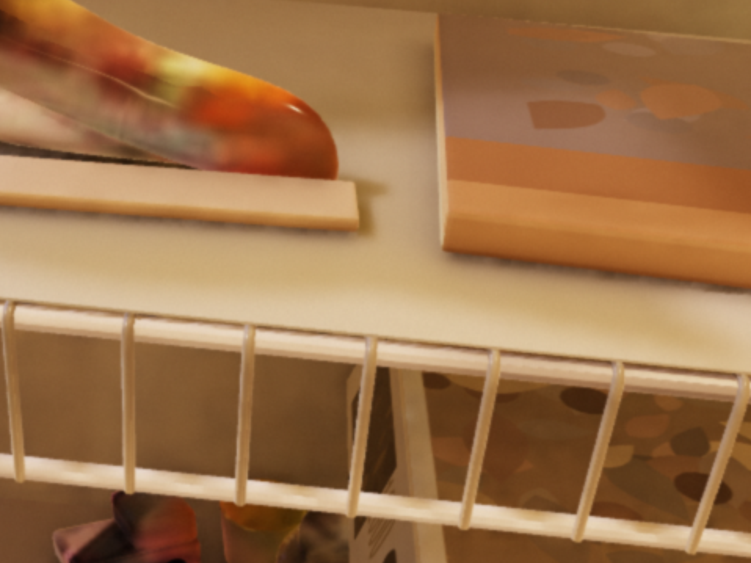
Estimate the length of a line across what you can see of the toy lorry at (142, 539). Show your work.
True size: about 7.2 cm
Edge pixels: (59, 560), (195, 526)
Apparent size = sqrt((195 - 59)^2 + (560 - 526)^2) = 140 px
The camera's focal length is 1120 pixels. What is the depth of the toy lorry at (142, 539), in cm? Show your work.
Depth = focal length * true size / apparent size = 1120 * 7.2 / 140 = 57.6 cm
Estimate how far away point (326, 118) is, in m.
0.35
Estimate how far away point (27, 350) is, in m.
0.60
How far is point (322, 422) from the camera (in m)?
0.61
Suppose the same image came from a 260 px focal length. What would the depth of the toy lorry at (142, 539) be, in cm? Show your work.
Depth = focal length * true size / apparent size = 260 * 7.2 / 140 = 13.4 cm
